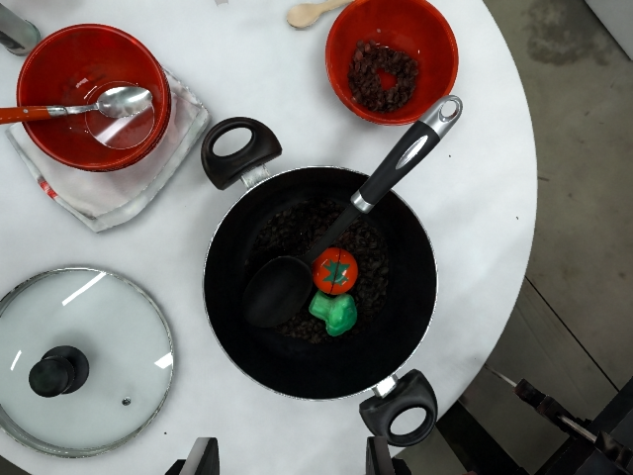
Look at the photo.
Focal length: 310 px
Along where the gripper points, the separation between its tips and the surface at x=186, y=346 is 27.4 cm.
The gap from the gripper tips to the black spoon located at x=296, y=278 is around 28.5 cm.
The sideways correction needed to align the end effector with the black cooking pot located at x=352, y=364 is 5.3 cm right.
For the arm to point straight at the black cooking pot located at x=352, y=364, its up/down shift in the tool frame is 13.1 cm down.
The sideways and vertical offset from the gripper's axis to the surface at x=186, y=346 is 16.6 cm left and 13.1 cm down.
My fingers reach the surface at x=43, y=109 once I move 29.3 cm left, 16.7 cm up and 26.4 cm forward.
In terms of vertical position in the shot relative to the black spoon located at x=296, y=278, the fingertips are further down.
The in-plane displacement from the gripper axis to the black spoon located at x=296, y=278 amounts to 1.8 cm left and 3.7 cm down.
